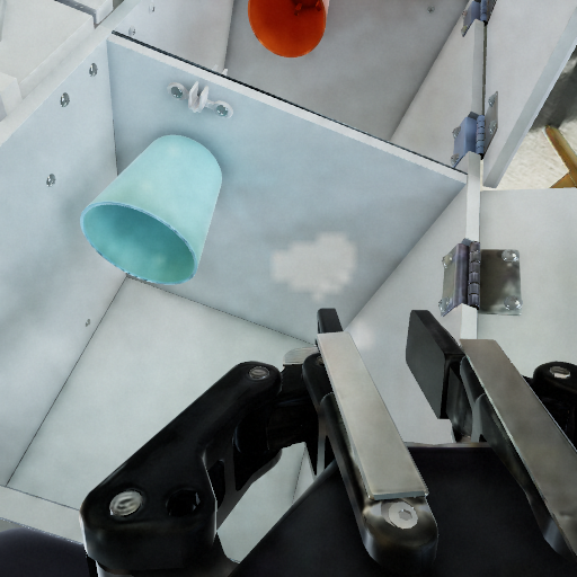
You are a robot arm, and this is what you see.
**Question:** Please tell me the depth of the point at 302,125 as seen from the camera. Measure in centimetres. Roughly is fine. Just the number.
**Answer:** 29

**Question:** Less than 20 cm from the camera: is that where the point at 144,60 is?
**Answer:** no

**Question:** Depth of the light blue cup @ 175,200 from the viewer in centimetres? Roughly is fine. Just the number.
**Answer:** 27

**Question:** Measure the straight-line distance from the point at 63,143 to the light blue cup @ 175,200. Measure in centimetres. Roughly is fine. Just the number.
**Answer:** 7

